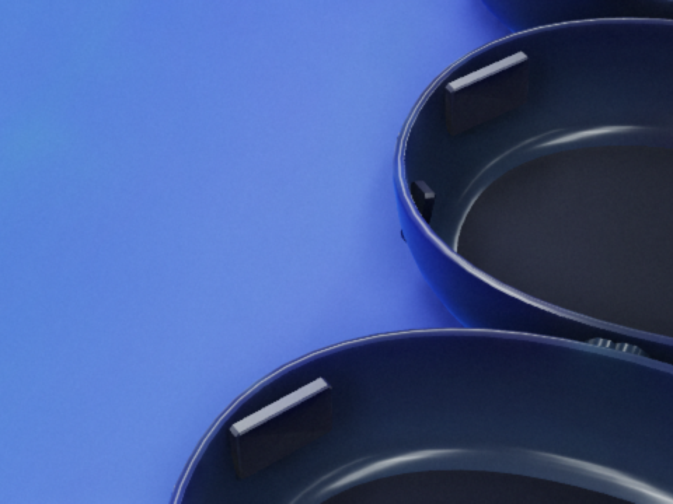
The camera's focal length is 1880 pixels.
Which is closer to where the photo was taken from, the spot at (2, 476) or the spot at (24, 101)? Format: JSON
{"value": "spot at (2, 476)"}
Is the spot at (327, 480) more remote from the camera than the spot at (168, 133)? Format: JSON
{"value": false}
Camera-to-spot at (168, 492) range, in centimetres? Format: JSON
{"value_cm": 28.3}
